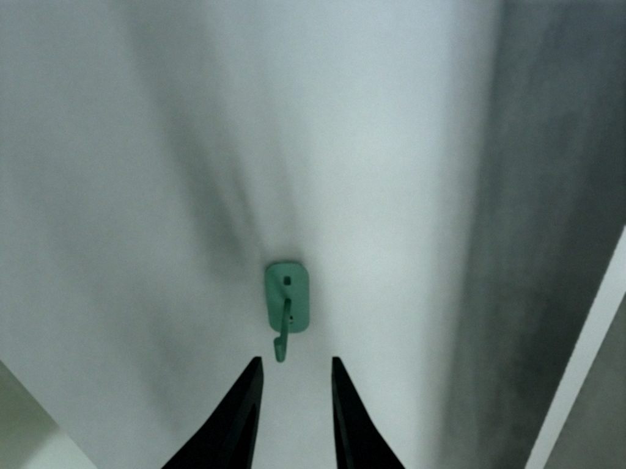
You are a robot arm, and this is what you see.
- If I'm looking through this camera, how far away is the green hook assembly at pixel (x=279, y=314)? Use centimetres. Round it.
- 13 centimetres
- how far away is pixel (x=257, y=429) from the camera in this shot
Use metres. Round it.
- 0.09 metres
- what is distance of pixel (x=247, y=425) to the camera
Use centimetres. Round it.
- 8 centimetres
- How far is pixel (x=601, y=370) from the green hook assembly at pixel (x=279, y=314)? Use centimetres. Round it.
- 19 centimetres
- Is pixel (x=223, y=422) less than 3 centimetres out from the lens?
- No
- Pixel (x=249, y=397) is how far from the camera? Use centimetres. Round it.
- 8 centimetres
